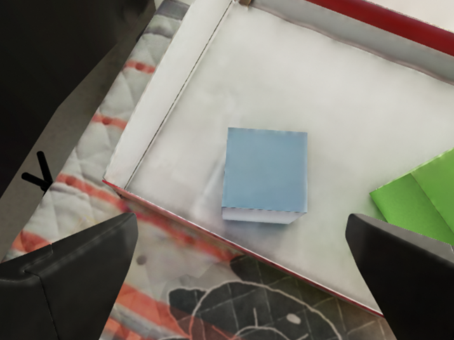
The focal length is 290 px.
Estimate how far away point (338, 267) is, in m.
0.244
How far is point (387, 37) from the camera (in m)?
0.278
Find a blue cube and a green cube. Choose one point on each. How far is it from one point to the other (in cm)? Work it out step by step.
Blue cube: at (280, 170), depth ≈ 20.3 cm
Green cube: at (435, 203), depth ≈ 19.4 cm
Offset across the image ≈ 10.6 cm
Depth offset = 20.3 − 19.4 = 0.9 cm
Distance = √(offset across the image² + depth offset²) = √(10.6² + 0.9²) = 10.6 cm
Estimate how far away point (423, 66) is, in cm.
28.2
